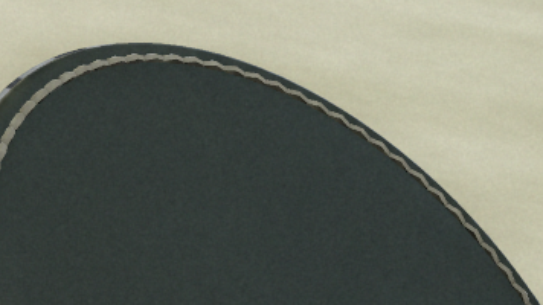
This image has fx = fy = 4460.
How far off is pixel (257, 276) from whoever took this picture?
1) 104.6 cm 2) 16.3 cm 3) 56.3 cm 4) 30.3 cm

3

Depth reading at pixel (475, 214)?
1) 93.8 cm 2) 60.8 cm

2

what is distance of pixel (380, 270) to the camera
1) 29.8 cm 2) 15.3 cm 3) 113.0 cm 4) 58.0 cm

4

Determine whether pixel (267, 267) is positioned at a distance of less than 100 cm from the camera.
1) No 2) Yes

2

